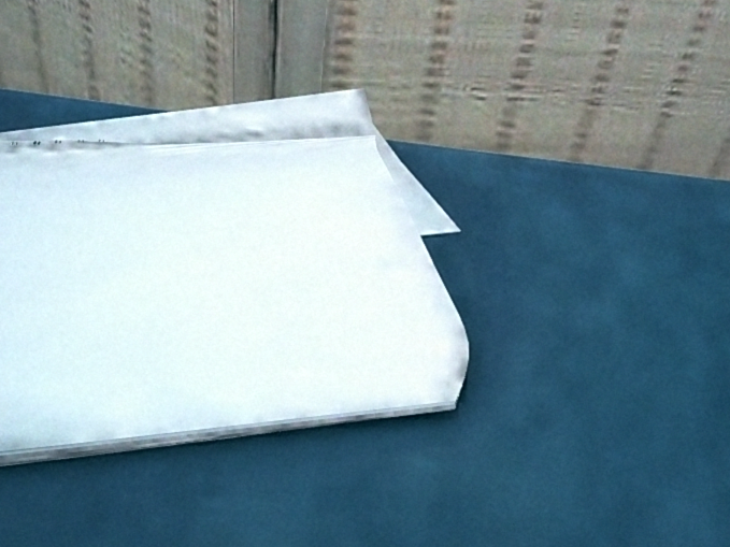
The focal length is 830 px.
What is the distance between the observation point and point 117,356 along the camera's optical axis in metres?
0.278

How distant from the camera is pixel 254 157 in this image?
0.342 meters

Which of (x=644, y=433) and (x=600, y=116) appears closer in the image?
(x=644, y=433)

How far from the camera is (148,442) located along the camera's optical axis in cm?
26.7

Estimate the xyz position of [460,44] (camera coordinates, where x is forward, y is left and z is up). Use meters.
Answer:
(0.556, -0.064, 0.154)

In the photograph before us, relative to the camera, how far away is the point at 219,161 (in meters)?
0.338

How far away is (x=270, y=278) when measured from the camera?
299 mm

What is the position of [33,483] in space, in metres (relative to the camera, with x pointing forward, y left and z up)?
(0.257, 0.097, -0.062)

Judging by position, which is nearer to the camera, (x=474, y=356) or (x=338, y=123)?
(x=474, y=356)

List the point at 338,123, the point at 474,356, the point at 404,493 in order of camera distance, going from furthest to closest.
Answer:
the point at 338,123, the point at 474,356, the point at 404,493

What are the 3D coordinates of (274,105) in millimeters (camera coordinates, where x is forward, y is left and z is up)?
(387, 41, 77)

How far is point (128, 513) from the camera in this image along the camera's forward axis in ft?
0.829

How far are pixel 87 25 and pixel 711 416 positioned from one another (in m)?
0.536

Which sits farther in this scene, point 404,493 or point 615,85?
point 615,85

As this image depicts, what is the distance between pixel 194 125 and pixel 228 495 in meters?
0.180

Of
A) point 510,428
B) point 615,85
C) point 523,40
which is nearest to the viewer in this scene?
point 510,428

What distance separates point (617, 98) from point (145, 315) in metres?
0.437

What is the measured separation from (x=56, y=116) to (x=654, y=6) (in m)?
0.394

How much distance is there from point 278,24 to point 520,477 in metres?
0.346

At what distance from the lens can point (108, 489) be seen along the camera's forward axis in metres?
0.258

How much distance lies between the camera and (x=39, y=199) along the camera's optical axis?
319mm

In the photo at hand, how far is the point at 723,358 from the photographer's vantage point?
324 mm

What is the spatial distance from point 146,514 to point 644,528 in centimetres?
15.5
